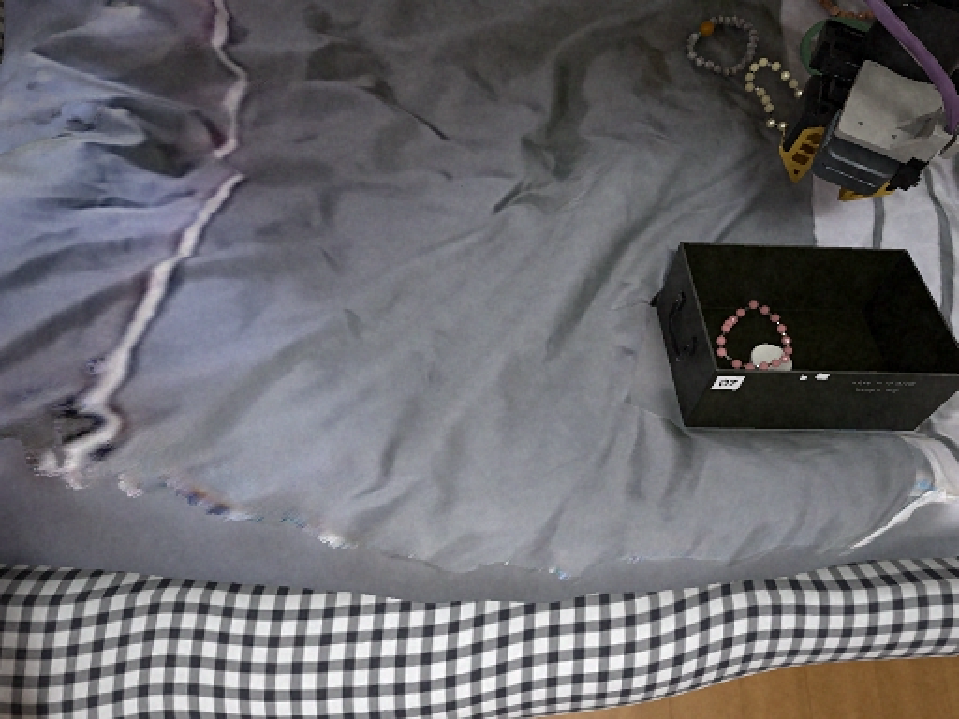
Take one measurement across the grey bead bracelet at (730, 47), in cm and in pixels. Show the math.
True size ≈ 5.7 cm
Opposite edges: (699, 29), (750, 60)
Size in the image = sqrt((750 - 699)^2 + (60 - 29)^2) = 60 px
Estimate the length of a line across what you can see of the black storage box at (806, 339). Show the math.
True size ≈ 14.0 cm
Opposite edges: (806, 428), (808, 245)
Size in the image = sqrt((808 - 806)^2 + (428 - 245)^2) = 183 px
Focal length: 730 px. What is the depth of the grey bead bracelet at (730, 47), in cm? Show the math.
Distance = focal length * true size / size in the image = 730 * 5.7 / 60 = 69.3 cm
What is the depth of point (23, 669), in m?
0.49
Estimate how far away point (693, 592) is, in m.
0.51
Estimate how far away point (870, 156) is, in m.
0.42
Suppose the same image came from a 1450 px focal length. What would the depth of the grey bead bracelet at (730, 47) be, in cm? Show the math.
Distance = focal length * true size / size in the image = 1450 * 5.7 / 60 = 137.8 cm
